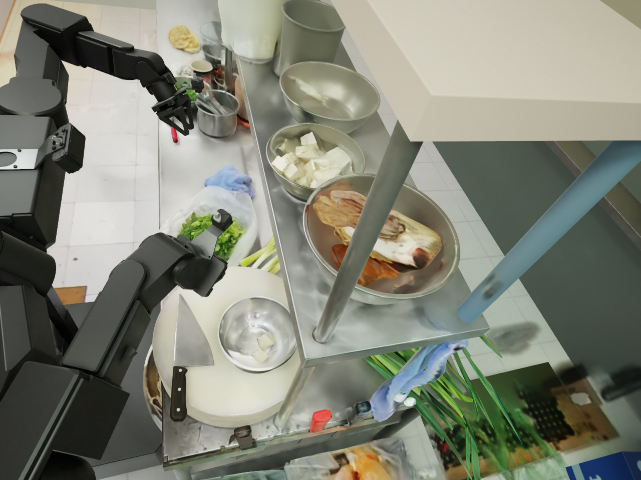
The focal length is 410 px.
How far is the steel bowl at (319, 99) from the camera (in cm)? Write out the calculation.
Real size ≈ 21.0 cm
Edges: (279, 84), (378, 107)
Size in pixels = √((378 − 279)² + (107 − 84)²) = 102 px
Depth = focal length × real size ÷ size in pixels = 410 × 21.0 ÷ 102 = 84.4 cm
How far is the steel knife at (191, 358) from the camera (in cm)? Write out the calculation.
Real size ≈ 8.2 cm
Edges: (174, 357), (213, 360)
Size in pixels = √((213 − 174)² + (360 − 357)²) = 39 px
Depth = focal length × real size ÷ size in pixels = 410 × 8.2 ÷ 39 = 86.2 cm
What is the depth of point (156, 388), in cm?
113.0
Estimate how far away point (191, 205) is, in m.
1.229
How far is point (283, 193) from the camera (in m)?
0.735
